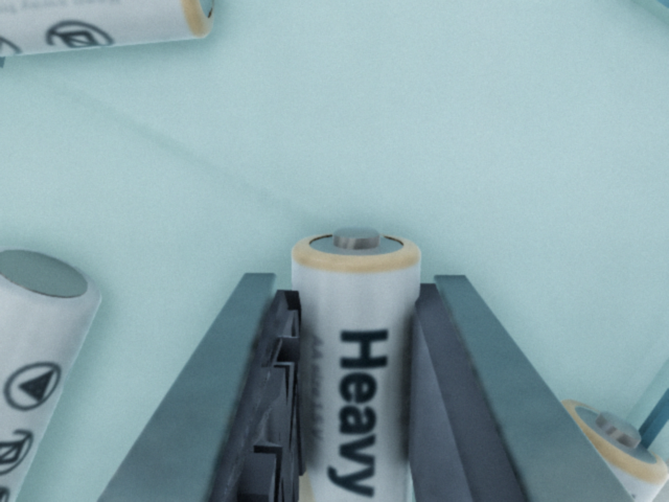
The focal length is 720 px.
### Is pixel (292, 223) in excess of 20 centimetres from the lens?
no

### Is pixel (15, 138) in excess of 4.4 centimetres from the lens?
yes

### Is pixel (356, 293) in excess of 10 centimetres from the lens?
no

### Is pixel (603, 205) in excess of 4 centimetres from the lens?
yes

